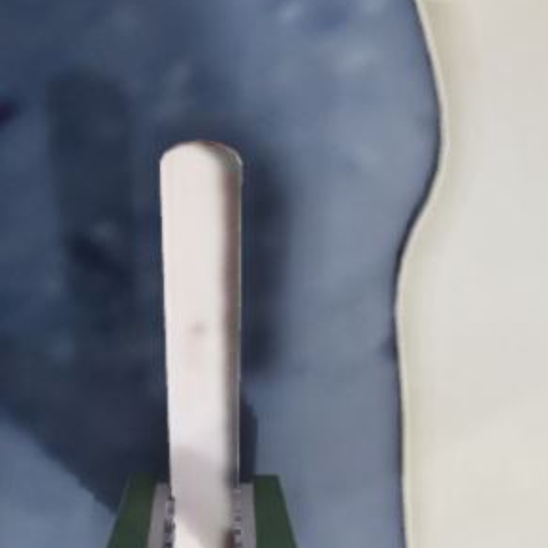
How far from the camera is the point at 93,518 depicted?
7.32 inches

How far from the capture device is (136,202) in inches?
6.34

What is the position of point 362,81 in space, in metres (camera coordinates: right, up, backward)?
(0.013, 0.029, -0.155)

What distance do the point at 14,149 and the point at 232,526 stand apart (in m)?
0.07

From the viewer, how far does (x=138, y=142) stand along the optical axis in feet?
0.52

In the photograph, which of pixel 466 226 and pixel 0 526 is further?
pixel 0 526

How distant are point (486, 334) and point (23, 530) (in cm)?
9.4

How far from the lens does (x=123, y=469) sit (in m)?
0.18

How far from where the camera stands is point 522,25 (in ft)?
0.50

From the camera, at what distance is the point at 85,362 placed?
0.17m

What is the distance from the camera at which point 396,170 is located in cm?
16.1

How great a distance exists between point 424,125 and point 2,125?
65mm

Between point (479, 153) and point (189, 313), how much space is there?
0.169ft

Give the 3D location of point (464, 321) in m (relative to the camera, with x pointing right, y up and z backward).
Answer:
(0.032, -0.008, -0.171)

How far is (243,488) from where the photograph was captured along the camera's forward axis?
0.17 metres
